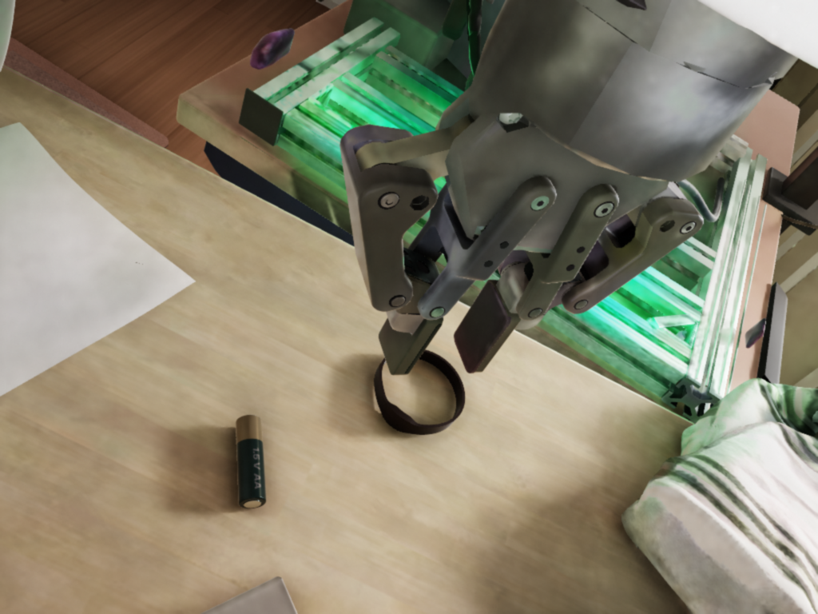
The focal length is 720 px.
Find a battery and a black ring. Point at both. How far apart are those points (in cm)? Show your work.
Battery: at (248, 480), depth ≈ 37.0 cm
Black ring: at (407, 426), depth ≈ 43.2 cm
Difference across the image ≈ 8.4 cm
Depth difference = 43.2 - 37.0 = 6.2 cm
Distance = √(difference across the image² + depth difference²) = √(8.4² + 6.2²) = 10.4 cm
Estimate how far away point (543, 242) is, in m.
0.24
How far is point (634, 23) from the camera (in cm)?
16.2
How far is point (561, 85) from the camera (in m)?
0.18
